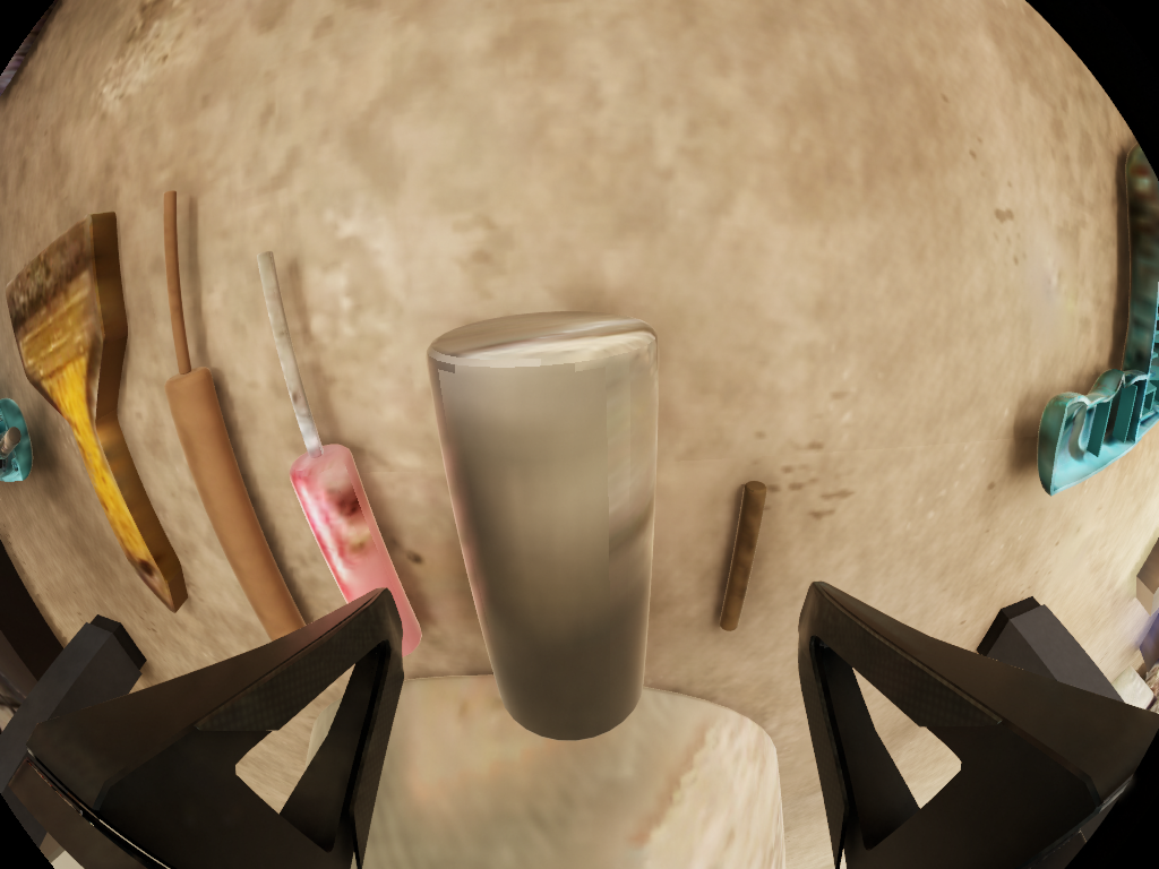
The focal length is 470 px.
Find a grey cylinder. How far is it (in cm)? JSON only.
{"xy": [566, 473], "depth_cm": 8.8}
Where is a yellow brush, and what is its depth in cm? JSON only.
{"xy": [75, 326], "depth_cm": 10.4}
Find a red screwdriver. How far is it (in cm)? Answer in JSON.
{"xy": [338, 540], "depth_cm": 13.1}
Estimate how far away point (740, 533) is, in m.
0.150
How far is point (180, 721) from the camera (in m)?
0.036
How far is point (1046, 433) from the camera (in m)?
0.120
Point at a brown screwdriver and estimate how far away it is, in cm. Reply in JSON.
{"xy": [208, 421], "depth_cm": 12.3}
